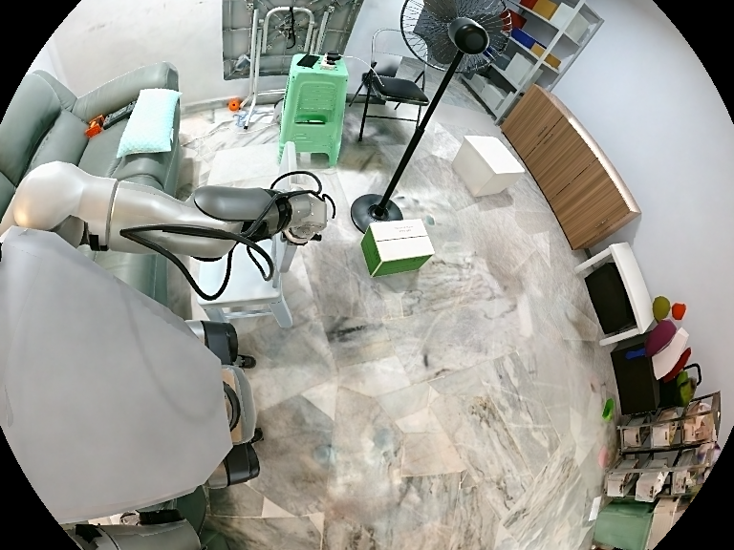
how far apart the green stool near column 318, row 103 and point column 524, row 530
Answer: 104.8 inches
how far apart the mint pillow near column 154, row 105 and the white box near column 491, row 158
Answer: 76.7 inches
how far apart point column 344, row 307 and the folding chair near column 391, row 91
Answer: 52.4 inches
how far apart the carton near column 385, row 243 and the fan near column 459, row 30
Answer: 35.2 inches
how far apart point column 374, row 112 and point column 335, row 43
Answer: 26.9 inches
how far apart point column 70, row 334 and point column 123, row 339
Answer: 2.1 inches
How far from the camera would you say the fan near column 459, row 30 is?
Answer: 20.9 inches
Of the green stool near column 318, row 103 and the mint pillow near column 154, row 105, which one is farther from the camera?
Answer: the green stool
